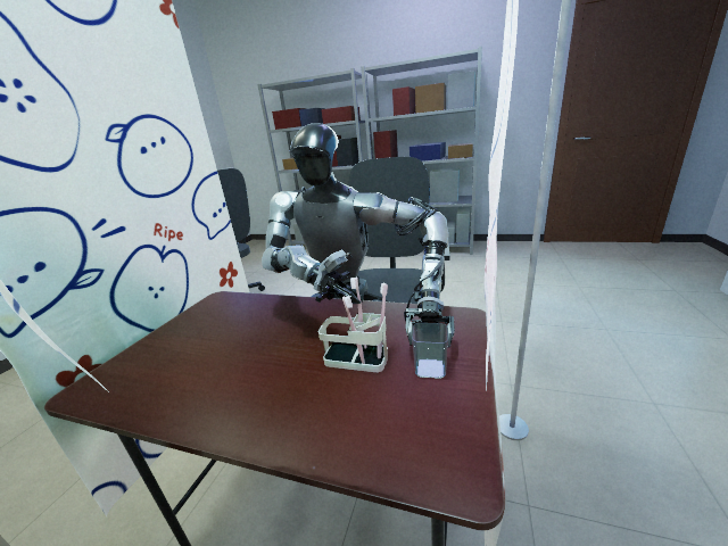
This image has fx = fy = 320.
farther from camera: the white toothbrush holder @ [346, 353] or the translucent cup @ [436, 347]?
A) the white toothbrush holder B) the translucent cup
A) the white toothbrush holder
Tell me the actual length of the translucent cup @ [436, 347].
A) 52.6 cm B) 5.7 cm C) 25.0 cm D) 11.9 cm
D) 11.9 cm
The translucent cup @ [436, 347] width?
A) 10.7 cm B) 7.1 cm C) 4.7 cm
B) 7.1 cm
